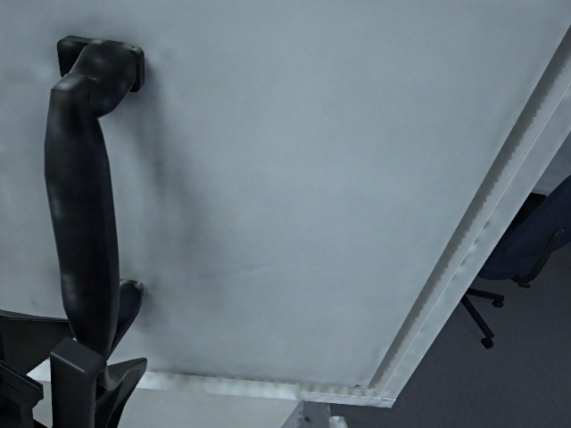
How much farther the spot at 219,160 is than the spot at 166,6 from the camera: 52mm.
How much farther the spot at 453,93 is than the spot at 96,176 from the camera: 42mm.
How much farther the spot at 131,314 is than the spot at 19,160 from the camera: 48mm.
